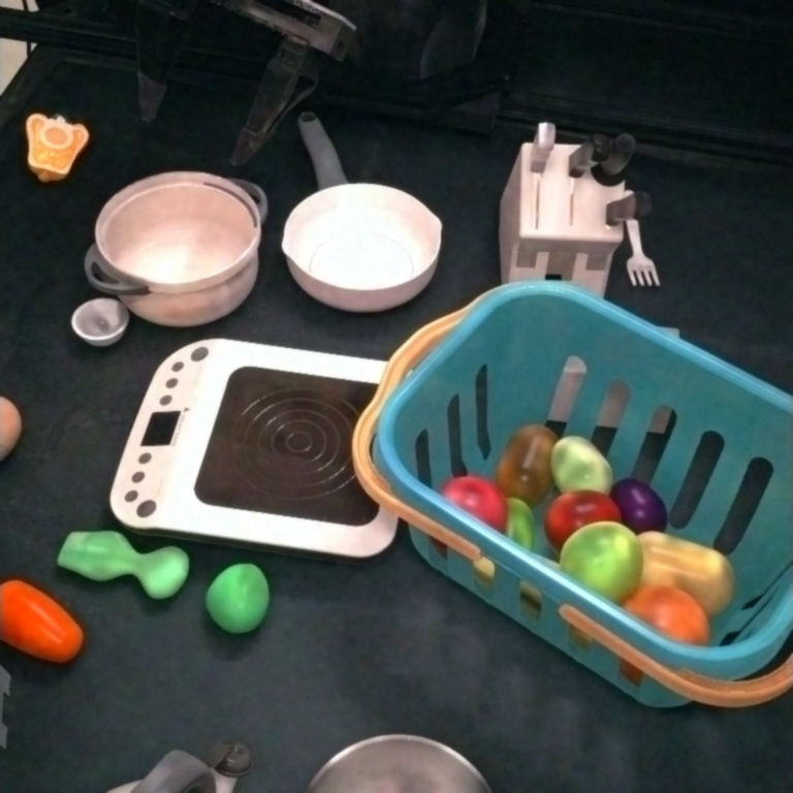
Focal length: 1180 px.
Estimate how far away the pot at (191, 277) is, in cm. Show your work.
Real size: about 11.6 cm
Edges: (95, 232), (257, 262)
Apparent size = sqrt((257 - 95)^2 + (262 - 232)^2) = 165 px
Depth = focal length * real size / apparent size = 1180 * 11.6 / 165 = 83.0 cm
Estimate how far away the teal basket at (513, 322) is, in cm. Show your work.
Real size: about 19.3 cm
Edges: (534, 632), (684, 340)
Apparent size = sqrt((684 - 534)^2 + (632 - 340)^2) = 328 px
Depth = focal length * real size / apparent size = 1180 * 19.3 / 328 = 69.4 cm
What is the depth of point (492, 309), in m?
0.693
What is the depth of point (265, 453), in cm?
74.2
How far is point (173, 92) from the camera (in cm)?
102.2
